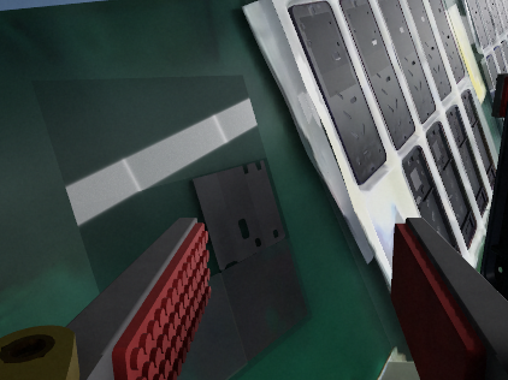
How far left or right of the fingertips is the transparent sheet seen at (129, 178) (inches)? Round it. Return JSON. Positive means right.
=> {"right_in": -4}
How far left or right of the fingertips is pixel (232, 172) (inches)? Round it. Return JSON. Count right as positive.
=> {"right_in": -2}
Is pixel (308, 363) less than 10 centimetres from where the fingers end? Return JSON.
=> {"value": false}
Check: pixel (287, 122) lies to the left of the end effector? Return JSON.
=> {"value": true}
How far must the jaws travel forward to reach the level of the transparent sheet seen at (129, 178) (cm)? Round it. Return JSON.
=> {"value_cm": 13}
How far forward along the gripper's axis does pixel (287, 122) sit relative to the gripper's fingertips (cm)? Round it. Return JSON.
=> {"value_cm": 27}
